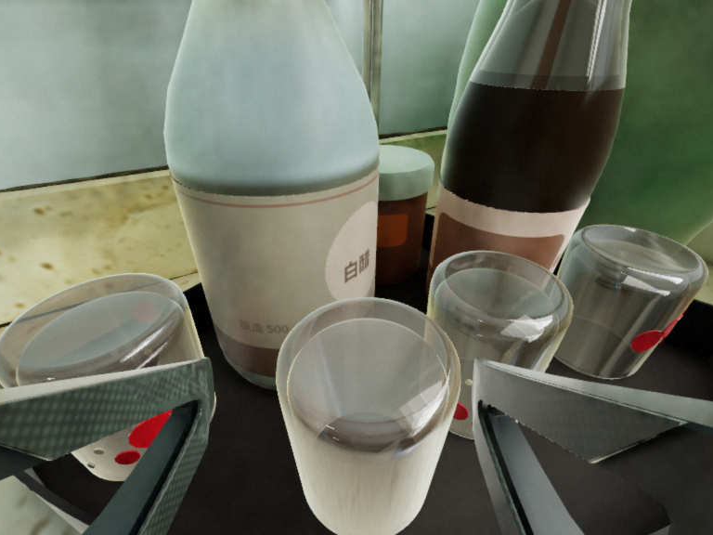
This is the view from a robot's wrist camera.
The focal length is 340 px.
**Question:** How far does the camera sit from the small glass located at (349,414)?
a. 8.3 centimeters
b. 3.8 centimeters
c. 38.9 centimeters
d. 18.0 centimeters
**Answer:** a. 8.3 centimeters

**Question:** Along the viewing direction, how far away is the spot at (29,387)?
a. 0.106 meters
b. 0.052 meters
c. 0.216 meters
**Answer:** b. 0.052 meters

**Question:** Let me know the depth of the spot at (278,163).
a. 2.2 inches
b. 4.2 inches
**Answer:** b. 4.2 inches

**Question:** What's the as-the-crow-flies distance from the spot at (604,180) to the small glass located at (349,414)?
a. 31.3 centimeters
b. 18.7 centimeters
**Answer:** b. 18.7 centimeters

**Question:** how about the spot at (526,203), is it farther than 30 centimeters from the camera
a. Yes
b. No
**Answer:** b. No

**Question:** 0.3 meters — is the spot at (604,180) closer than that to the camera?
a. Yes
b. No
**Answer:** a. Yes

